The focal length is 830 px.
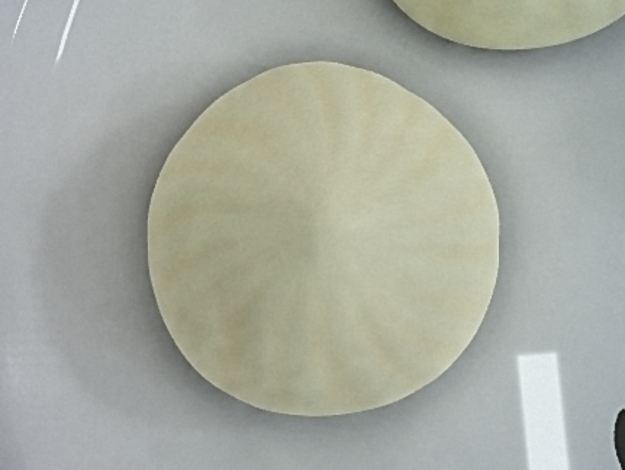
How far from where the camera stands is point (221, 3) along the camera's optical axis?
8.54 inches

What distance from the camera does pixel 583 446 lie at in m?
0.21

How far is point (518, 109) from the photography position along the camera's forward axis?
0.704ft

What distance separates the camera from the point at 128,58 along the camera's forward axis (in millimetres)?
213

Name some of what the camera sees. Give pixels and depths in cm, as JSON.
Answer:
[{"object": "cream baozi", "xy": [308, 200], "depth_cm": 16.5}]

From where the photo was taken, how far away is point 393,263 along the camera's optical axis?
169 mm

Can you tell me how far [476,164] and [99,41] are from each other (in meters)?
0.10

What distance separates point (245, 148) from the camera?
17.6cm

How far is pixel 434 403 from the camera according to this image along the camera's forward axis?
0.687ft

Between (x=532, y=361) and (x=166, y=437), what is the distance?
3.65 inches

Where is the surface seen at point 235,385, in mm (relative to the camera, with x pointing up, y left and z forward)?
(-33, 17, 185)

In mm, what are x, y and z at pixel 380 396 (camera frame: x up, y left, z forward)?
(-36, -15, 186)

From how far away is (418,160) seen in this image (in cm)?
17.6

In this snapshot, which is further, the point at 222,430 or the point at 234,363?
the point at 222,430

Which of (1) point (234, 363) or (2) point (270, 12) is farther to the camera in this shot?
(2) point (270, 12)

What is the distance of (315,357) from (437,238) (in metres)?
0.04

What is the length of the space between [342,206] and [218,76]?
0.07 metres

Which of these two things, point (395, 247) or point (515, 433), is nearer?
point (395, 247)
